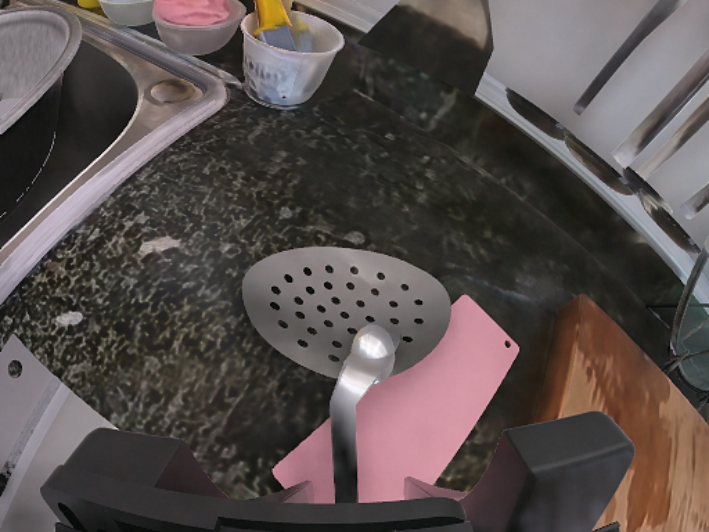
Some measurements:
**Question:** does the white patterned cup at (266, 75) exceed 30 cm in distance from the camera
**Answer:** Nope

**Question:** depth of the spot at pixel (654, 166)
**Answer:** The depth is 19.8 cm.

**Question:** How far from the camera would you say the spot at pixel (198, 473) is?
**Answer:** About 5.0 cm.

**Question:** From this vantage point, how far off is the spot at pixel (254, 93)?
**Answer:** The depth is 27.7 cm.

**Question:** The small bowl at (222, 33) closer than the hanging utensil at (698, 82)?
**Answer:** Nope

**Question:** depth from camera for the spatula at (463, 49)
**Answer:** About 20.2 cm.

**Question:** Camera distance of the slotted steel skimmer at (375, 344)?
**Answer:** It's 16.3 cm away.

